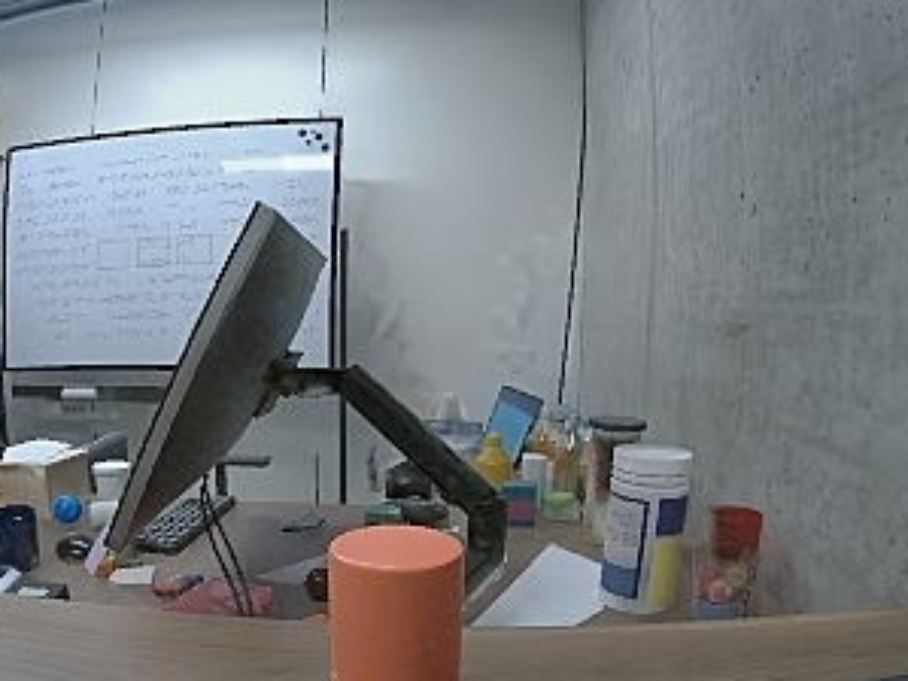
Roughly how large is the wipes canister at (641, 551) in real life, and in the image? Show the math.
Physical size ~ 22.1 cm
Edge pixels: (635, 613), (654, 444)
Size in the image = sqrt((654 - 635)**2 + (613 - 444)**2) = 170 px
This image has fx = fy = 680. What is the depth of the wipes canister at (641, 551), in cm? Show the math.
Distance = focal length * physical size / size in the image = 680 * 22.1 / 170 = 88.4 cm
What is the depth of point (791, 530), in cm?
83.5
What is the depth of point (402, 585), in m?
0.116
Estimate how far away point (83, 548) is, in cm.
94.5
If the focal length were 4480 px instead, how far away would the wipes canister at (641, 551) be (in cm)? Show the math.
Distance = focal length * physical size / size in the image = 4480 * 22.1 / 170 = 582.4 cm
